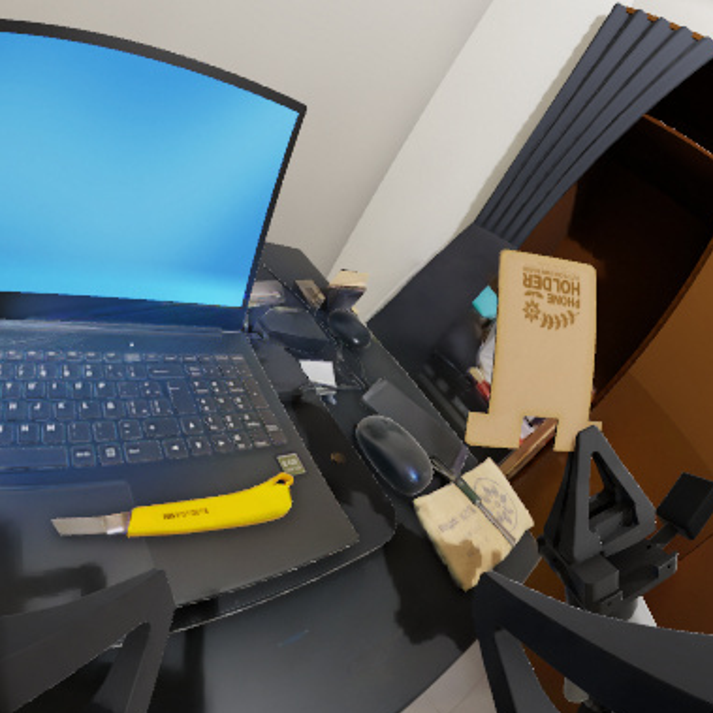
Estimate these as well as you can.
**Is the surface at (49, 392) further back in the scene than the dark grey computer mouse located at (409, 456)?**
nope

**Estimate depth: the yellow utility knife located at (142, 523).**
roughly 16.0 centimetres

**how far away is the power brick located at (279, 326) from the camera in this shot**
roughly 42.2 centimetres

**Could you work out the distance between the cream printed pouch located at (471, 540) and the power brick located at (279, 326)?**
roughly 31.8 centimetres

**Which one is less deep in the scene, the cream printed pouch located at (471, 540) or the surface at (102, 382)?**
the surface at (102, 382)

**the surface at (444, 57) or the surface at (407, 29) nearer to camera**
the surface at (407, 29)

